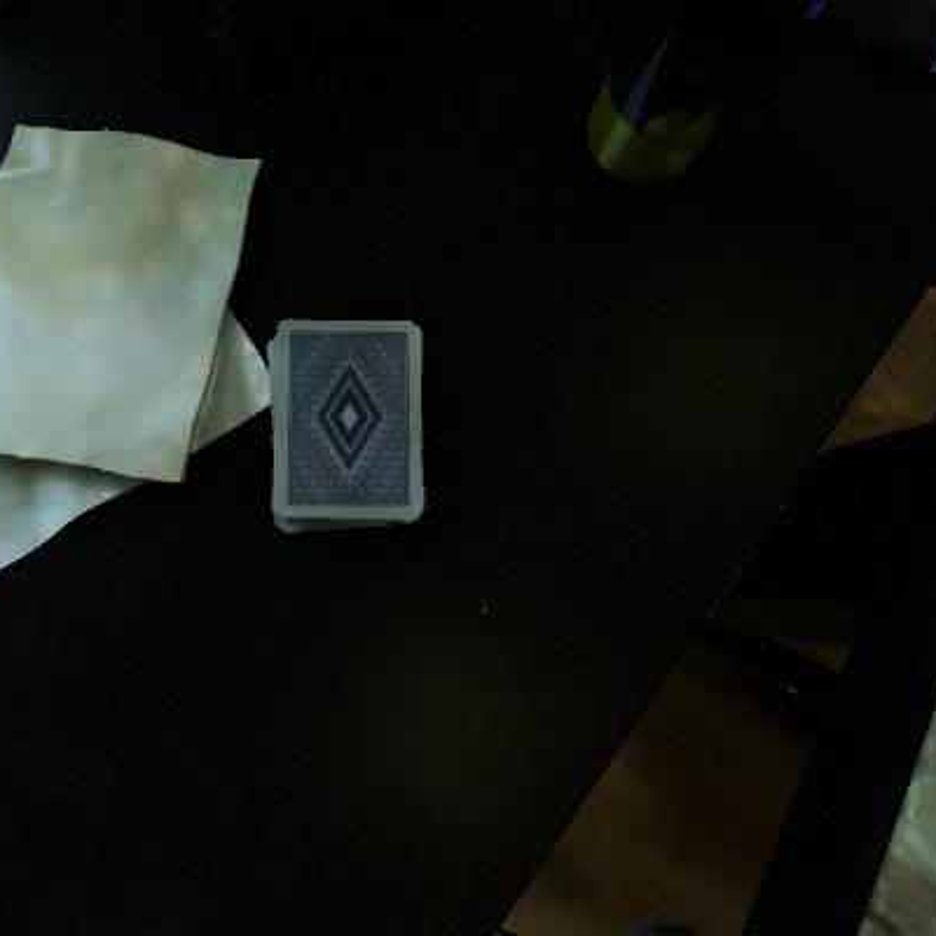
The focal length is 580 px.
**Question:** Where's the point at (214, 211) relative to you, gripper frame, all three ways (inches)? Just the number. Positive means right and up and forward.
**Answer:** -2.8, +4.5, +9.5

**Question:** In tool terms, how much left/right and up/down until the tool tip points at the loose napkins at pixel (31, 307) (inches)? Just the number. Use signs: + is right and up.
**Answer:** -5.8, +2.8

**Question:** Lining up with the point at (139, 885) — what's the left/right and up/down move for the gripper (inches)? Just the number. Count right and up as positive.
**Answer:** -3.6, -5.9

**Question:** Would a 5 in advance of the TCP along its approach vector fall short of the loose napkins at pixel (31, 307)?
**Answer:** yep

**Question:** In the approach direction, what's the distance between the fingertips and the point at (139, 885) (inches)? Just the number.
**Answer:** 4.0

